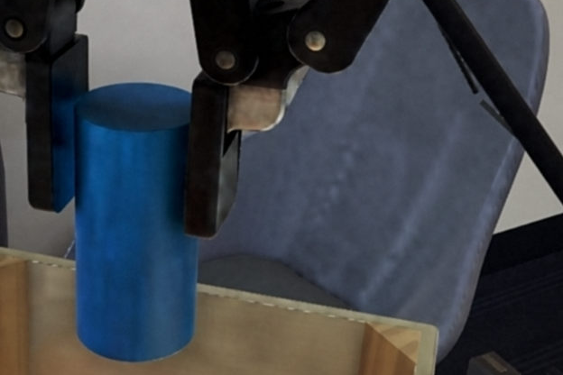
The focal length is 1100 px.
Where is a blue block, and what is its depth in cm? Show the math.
Pixel: (155, 293)
Opposite edges: (135, 83), (137, 362)
Span in the image = √((137 − 135)² + (362 − 83)²) = 279 px
Actual span ≈ 6.5 cm
Distance from the camera = focal length × actual span / span in the image = 1100 × 6.5 / 279 = 25.6 cm
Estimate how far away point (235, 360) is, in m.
0.304
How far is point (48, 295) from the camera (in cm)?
30.9
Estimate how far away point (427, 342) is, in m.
0.283
